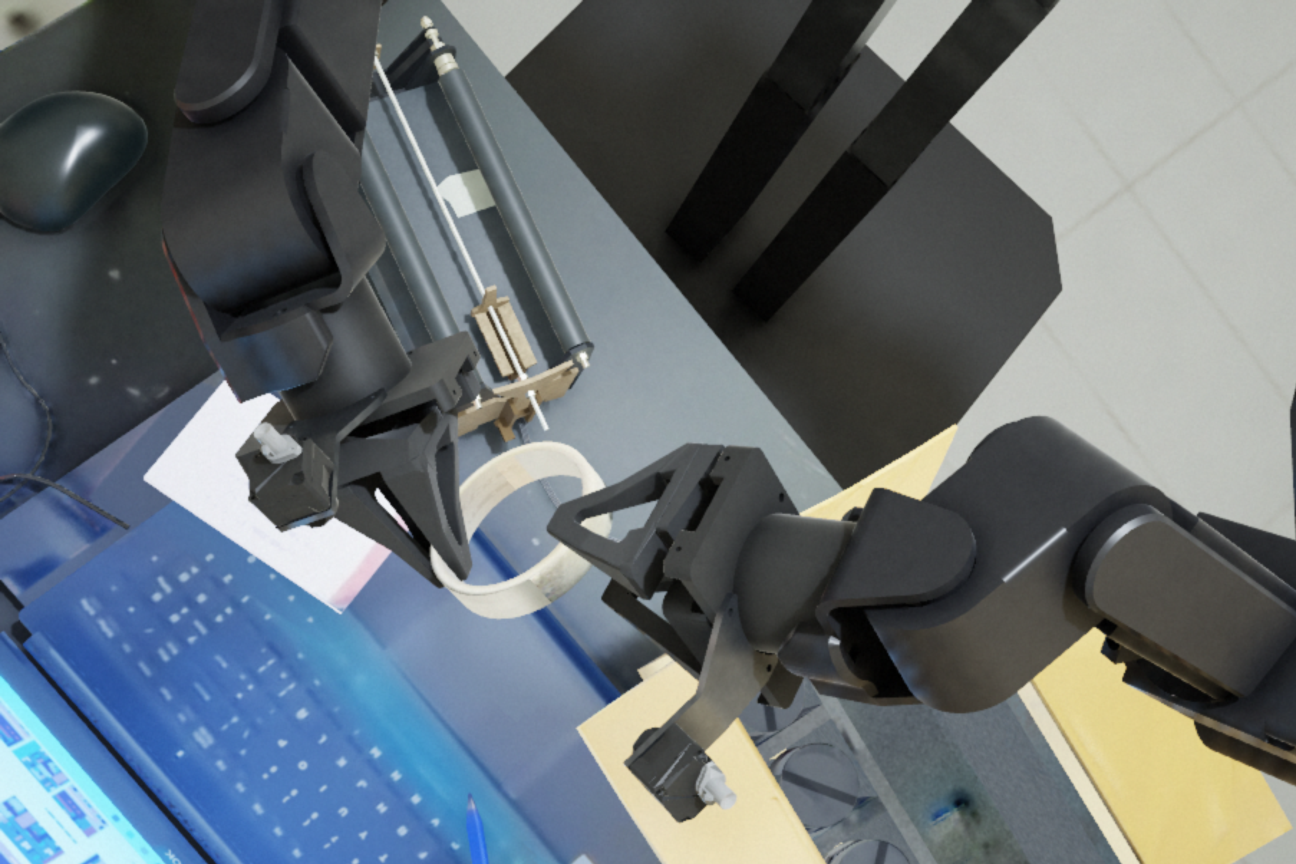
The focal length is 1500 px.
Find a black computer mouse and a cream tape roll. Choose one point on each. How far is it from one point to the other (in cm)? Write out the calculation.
Black computer mouse: at (75, 137), depth ≈ 90.1 cm
Cream tape roll: at (530, 458), depth ≈ 71.9 cm
Gap in the image plane ≈ 36.1 cm
Depth gap = 90.1 - 71.9 = 18.2 cm
Total distance = sqrt(gap in the image plane^2 + depth gap^2) = sqrt(36.1^2 + 18.2^2) = 40.4 cm
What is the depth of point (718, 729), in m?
0.588
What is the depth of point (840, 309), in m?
1.630
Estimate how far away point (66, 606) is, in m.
0.854
